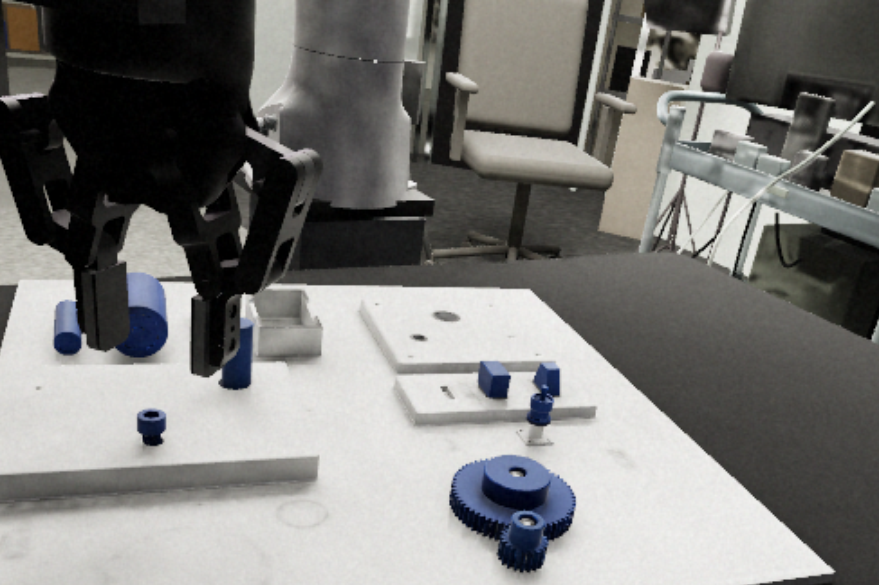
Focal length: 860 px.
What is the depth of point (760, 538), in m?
0.43
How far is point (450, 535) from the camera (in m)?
0.40
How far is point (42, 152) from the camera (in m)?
0.36
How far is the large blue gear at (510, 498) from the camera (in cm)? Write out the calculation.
Physical size ≈ 6.2 cm
Edge pixels: (449, 498), (575, 498)
Size in pixels = 575 − 449 = 126 px
Depth = focal length × physical size ÷ size in pixels = 860 × 6.2 ÷ 126 = 42.3 cm
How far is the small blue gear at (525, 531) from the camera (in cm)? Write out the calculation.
Physical size ≈ 2.6 cm
Edge pixels: (518, 568), (530, 511)
Size in pixels = √((530 − 518)² + (568 − 511)²) = 58 px
Depth = focal length × physical size ÷ size in pixels = 860 × 2.6 ÷ 58 = 38.6 cm
